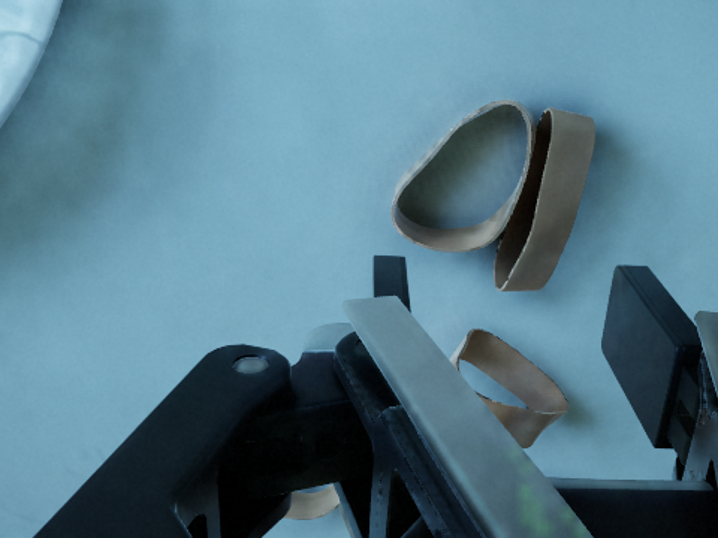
<question>Tell me the distance between the camera and the surface at (x=272, y=404).</question>
<answer>The distance from the camera to the surface at (x=272, y=404) is 116 mm.</answer>
<question>How far is the surface at (x=272, y=404) located from the rubber band at (x=558, y=195)?</question>
<answer>Straight-line distance, the surface at (x=272, y=404) to the rubber band at (x=558, y=195): 126 mm.</answer>
<question>Tell me: the rubber band at (x=558, y=195) or the surface at (x=44, y=329), which is nearer the camera?</question>
<answer>Between the rubber band at (x=558, y=195) and the surface at (x=44, y=329), the one that comes first in depth is the rubber band at (x=558, y=195).</answer>
<question>Please compare the surface at (x=488, y=528) and the surface at (x=8, y=277) and say which is nearer to the camera.</question>
<answer>Of the surface at (x=488, y=528) and the surface at (x=8, y=277), the shallower in depth is the surface at (x=488, y=528).</answer>
<question>Could you work out the distance between the surface at (x=121, y=461) and the surface at (x=361, y=390)?</question>
<answer>In the real scene, the surface at (x=121, y=461) and the surface at (x=361, y=390) are separated by 34 mm, point to point.</answer>
<question>Is it the surface at (x=361, y=390) or the surface at (x=685, y=133) that's closer to the camera?</question>
<answer>In the depth comparison of the surface at (x=361, y=390) and the surface at (x=685, y=133), the closer one is the surface at (x=361, y=390).</answer>
